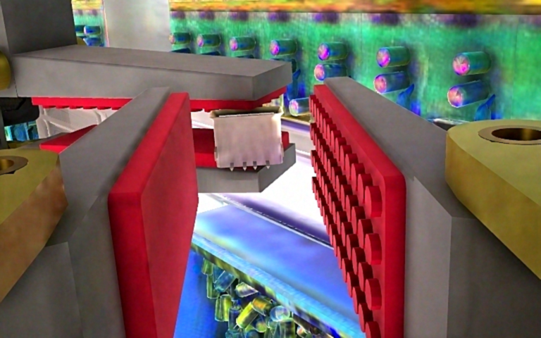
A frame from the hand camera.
Say how far the tool tip is from the silver metal component. Measure in meters.
Answer: About 0.009 m
I need to center on the point at [469, 41]. Shift left or right?
Answer: Right
Please give the three-axis offset from the jaws to the point at [246, 214]. Measure in meters.
Answer: Left 0.000 m; down 0.074 m; forward 0.156 m
Is the point at [303, 277] on the gripper's line, within 0.035 m?
Answer: No
Gripper frame: the point at [469, 41]'s up/down offset from the tool axis, in meters?
Answer: Up 0.013 m
How far to go forward till I'm level with the point at [303, 277], in meters?
Answer: About 0.086 m
0.2 m forward along the gripper axis — would that still leave it short of the point at [469, 41]?
Answer: No
